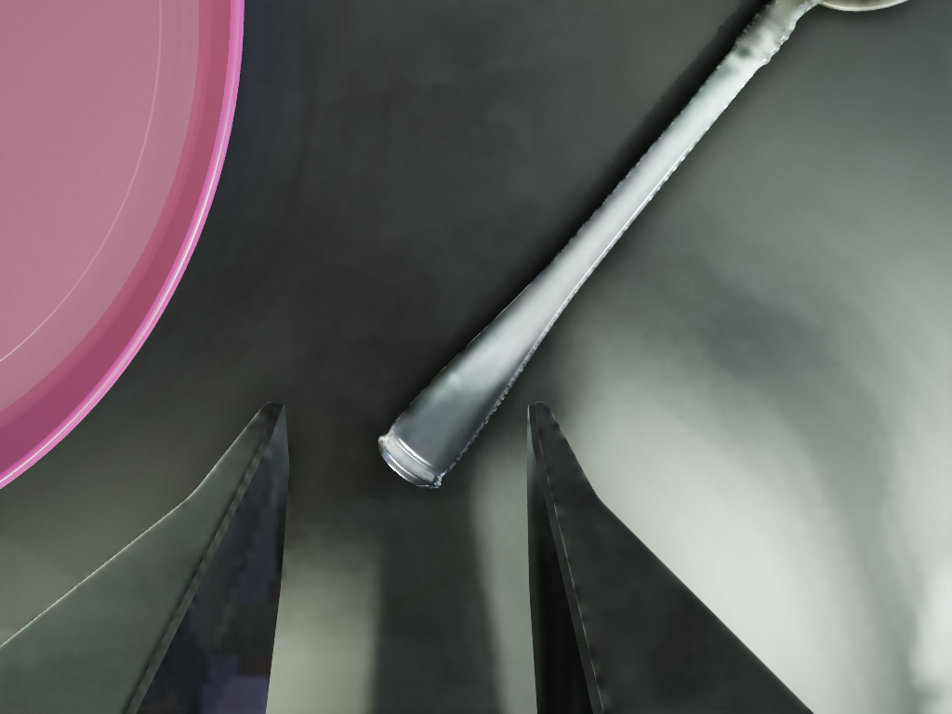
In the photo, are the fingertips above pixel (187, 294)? No
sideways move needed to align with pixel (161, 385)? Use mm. 45 mm to the left
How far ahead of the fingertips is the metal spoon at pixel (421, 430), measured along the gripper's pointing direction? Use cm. Roughly 2.0 cm
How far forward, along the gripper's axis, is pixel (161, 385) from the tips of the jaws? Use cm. Roughly 2.6 cm
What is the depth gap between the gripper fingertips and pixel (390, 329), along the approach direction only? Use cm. Roughly 2.8 cm
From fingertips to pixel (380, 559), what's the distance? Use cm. Roughly 3.9 cm
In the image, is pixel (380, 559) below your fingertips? Yes
